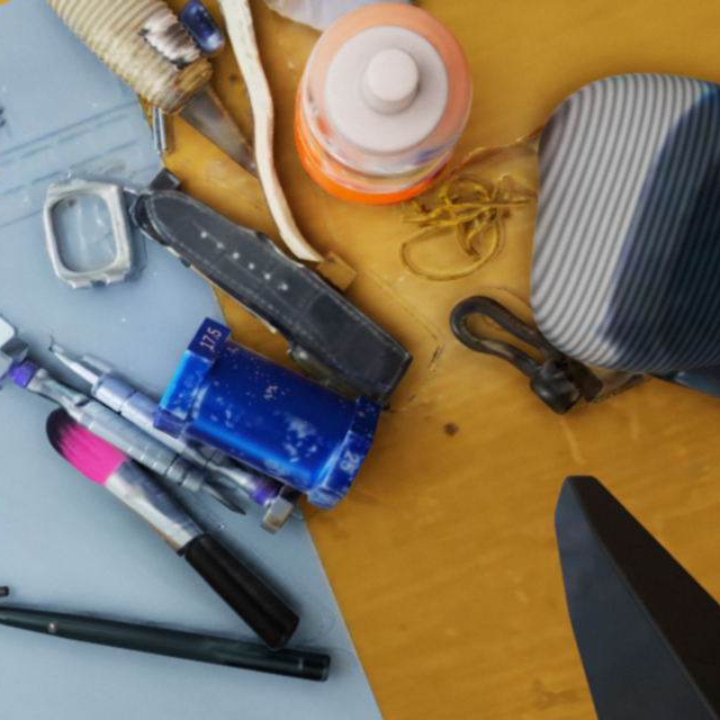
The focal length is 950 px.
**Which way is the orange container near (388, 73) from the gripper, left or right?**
right

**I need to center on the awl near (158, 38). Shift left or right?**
left

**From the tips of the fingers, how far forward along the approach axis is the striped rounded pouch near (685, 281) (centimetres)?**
15.5

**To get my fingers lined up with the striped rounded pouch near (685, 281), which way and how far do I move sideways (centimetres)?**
13.4 to the right

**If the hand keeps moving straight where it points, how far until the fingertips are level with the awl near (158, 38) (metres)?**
0.224

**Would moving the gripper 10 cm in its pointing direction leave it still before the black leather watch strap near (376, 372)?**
yes

